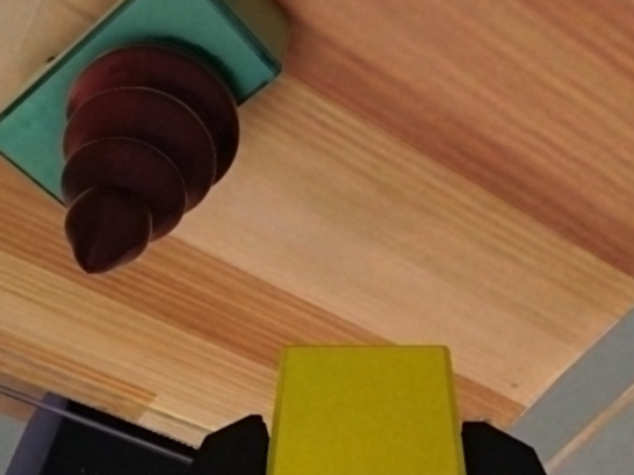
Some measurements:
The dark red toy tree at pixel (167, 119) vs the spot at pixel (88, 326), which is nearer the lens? dark red toy tree at pixel (167, 119)
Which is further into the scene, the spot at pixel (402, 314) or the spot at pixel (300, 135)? spot at pixel (402, 314)
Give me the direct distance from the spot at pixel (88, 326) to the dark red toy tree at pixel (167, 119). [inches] 4.7
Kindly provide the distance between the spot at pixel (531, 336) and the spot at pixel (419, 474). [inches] 5.1
